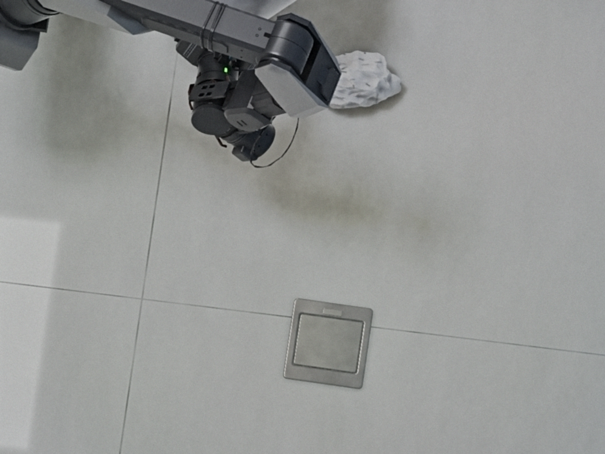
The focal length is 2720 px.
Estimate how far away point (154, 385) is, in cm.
394.1
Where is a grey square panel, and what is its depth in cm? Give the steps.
Location: (298, 371)
Edges: (322, 384), (333, 303)
Apparent span = sqrt((333 - 322)^2 + (384 - 303)^2) = 82 px
True span ≈ 12.1 cm
Depth = focal length * true span / apparent span = 2720 * 12.1 / 82 = 401.4 cm
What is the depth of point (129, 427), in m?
3.926
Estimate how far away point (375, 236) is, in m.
3.998
